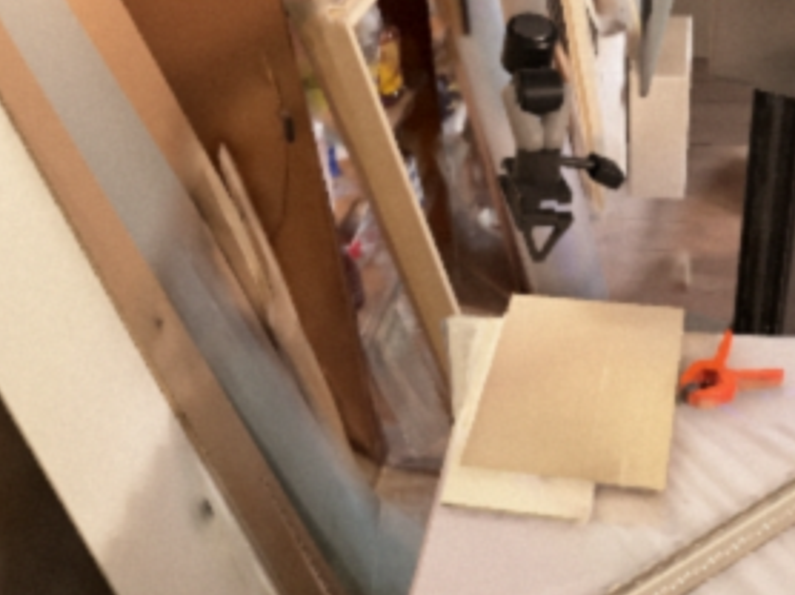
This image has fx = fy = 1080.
Of the long tan sheet at (315, 376) and the beige board at (533, 419), the one nearer the lens is the beige board.
The width of the beige board at (533, 419) is 8.3 inches.
The white tablecloth at (453, 593) appears at a camera distance of 39.6 inches.
